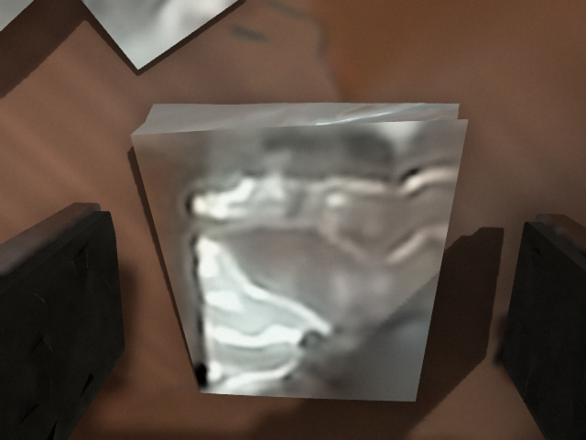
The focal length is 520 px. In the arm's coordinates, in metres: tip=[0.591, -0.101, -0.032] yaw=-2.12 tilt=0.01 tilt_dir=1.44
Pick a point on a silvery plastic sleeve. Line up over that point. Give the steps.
Silvery plastic sleeve: at (332, 256)
Going straight down, the gripper lands at: (313, 270)
Gap right in the picture ~ 0.003 m
Gap up in the picture ~ 0.003 m
Picture right, in the arm's axes = (cos(yaw), sin(yaw)) = (cos(-2.12), sin(-2.12)) = (-0.522, -0.853)
Picture up, in the arm's axes = (-sin(yaw), cos(yaw)) = (0.853, -0.522)
Move = gap right * picture right + gap up * picture up = 0.003 * (-0.522, -0.853) + 0.003 * (0.853, -0.522) = (0.001, -0.004) m
Goal = tip + move = (0.591, -0.101) + (0.001, -0.004) = (0.592, -0.105) m
Length of the move = sqrt(0.001**2 + (-0.004)**2) = 0.004 m
Lined up already (within 0.02 m)? 0.004 < 0.02, so yes
